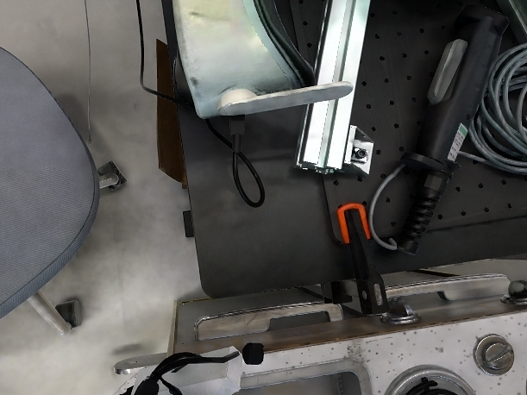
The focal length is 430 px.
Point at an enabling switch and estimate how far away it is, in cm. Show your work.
Pixel: (446, 137)
Opposite edges: (396, 247), (491, 9)
Size in the image = √((491 - 396)² + (247 - 9)²) = 256 px
Actual size ≈ 25.1 cm
Depth = focal length × actual size / size in the image = 430 × 25.1 / 256 = 42.2 cm
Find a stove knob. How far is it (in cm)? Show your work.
Pixel: (492, 358)
Opposite edges: (483, 351), (510, 359)
Size in the image = √((510 - 483)² + (359 - 351)²) = 28 px
Actual size ≈ 3.6 cm
Depth = focal length × actual size / size in the image = 430 × 3.6 / 28 = 55.3 cm
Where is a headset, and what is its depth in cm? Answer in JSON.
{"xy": [247, 44], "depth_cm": 30.8}
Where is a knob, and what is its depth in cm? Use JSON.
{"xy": [517, 293], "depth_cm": 64.7}
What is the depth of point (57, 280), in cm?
110.3
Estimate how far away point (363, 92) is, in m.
0.458
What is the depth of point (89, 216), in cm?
69.5
